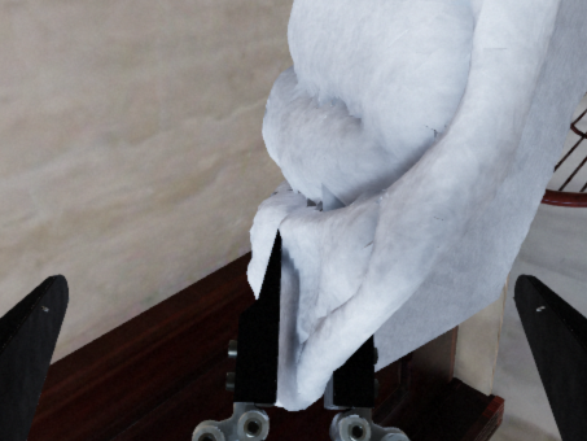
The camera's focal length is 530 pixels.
- Report the depth difference of the reddish-brown basket at (x=560, y=197) with respect to the spot at (x=42, y=70). Measure in millimetres. Answer in JSON.
- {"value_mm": 244}
- Now find how far the reddish-brown basket at (x=560, y=197) is from the spot at (x=218, y=184). Measure in millimetres. Answer in JSON.
- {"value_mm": 365}
- How much farther from the viewer is the spot at (x=218, y=184) than the spot at (x=360, y=1)? Measure in millimetres. Answer in JSON.
- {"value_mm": 314}
- I want to know how far the spot at (x=233, y=235) is from the camera. Measure in millimetres. Answer in JSON.
- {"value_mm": 481}
- Please report the distance between the lens and the spot at (x=5, y=139). Measure in millimetres. Answer in JSON.
- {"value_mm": 317}
